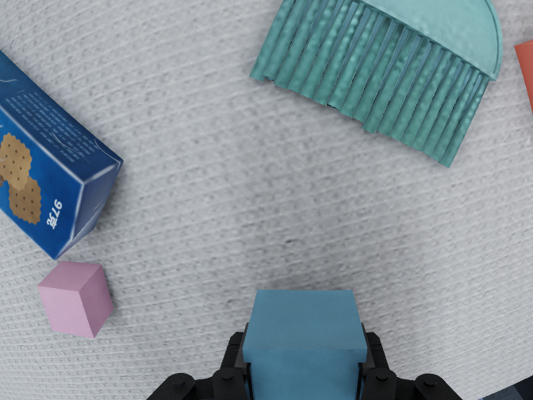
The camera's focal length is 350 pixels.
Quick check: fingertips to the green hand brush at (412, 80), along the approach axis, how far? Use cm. 4 cm in the pointing direction.
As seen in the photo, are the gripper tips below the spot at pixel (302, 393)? No.
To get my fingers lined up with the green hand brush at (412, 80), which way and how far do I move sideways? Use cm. Estimate: 6 cm right.
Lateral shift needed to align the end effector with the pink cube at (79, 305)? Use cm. About 13 cm left.
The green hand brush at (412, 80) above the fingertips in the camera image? Yes.
